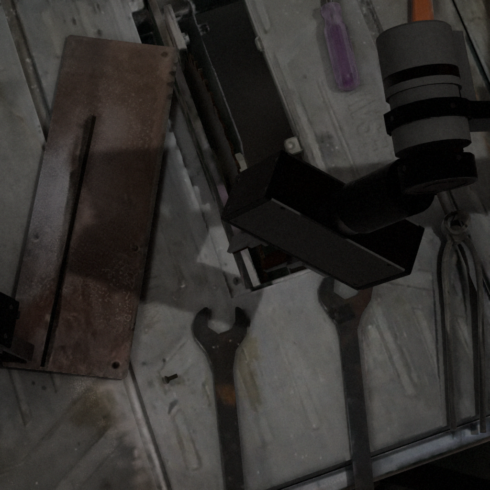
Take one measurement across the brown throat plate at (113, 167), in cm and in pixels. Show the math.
Real size: about 35.6 cm
Edges: (64, 372), (117, 40)
Size in the image = sqrt((117 - 64)^2 + (372 - 40)^2) = 336 px
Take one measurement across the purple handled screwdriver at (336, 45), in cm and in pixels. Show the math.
Real size: about 2.5 cm
Edges: (327, 48), (351, 42)
Size in the image = sqrt((351 - 327)^2 + (48 - 42)^2) = 25 px
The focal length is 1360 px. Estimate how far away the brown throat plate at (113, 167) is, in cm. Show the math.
Depth = focal length * real size / size in the image = 1360 * 35.6 / 336 = 144.1 cm
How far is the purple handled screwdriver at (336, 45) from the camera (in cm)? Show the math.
Depth = focal length * real size / size in the image = 1360 * 2.5 / 25 = 136.0 cm
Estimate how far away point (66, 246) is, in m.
1.354
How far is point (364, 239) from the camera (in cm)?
108.8
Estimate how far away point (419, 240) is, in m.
1.112
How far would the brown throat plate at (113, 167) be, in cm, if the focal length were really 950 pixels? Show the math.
Depth = focal length * real size / size in the image = 950 * 35.6 / 336 = 100.7 cm
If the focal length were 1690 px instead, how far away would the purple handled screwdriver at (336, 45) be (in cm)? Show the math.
Depth = focal length * real size / size in the image = 1690 * 2.5 / 25 = 169.0 cm
